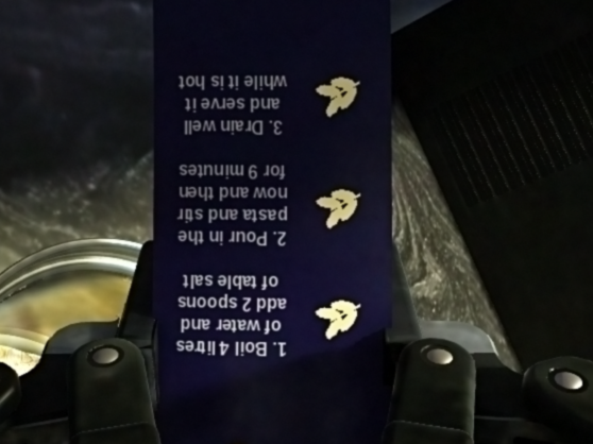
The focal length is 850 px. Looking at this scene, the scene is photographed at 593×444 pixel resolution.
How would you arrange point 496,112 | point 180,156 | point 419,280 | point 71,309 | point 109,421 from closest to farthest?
point 109,421, point 180,156, point 71,309, point 419,280, point 496,112

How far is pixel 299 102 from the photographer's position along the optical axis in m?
0.14

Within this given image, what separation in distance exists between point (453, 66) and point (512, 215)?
0.15 meters

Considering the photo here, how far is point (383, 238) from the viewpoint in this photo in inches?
5.70

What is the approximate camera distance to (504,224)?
0.79 metres

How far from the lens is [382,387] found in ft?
0.48

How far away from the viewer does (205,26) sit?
141mm

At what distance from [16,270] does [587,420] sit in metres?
0.19

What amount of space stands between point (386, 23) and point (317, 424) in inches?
2.72

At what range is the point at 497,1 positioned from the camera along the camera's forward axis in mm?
747

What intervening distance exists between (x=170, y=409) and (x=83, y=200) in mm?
303

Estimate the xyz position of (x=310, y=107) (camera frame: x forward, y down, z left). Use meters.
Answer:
(0.142, -0.019, -0.002)

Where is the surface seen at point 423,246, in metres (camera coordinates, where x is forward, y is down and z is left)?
(0.743, 0.021, -0.110)

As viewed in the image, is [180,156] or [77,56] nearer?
[180,156]

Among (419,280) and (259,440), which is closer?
(259,440)

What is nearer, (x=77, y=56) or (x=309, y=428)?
(x=309, y=428)

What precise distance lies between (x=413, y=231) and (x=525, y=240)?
0.12 m

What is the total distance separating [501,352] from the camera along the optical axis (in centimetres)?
79.4

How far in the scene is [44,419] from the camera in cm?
13.0

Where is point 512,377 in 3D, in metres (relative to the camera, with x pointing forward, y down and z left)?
(0.139, 0.025, -0.035)

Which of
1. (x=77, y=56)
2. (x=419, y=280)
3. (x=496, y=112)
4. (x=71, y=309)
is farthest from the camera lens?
(x=496, y=112)

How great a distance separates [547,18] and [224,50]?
64.8 centimetres

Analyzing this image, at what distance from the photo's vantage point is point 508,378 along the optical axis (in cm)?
13.9
